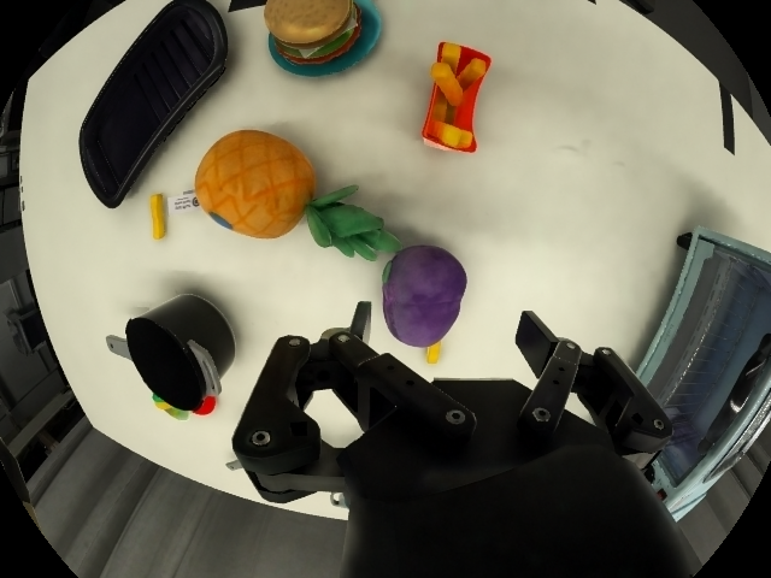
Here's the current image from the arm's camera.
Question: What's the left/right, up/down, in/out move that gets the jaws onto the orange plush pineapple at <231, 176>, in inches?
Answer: 5.3 to the left, then 3.3 up, then 0.8 forward

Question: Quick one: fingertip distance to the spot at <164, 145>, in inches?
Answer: 13.0

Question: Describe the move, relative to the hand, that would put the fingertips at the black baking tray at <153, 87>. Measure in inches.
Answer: 11.9 to the left, then 8.5 up, then 4.0 forward

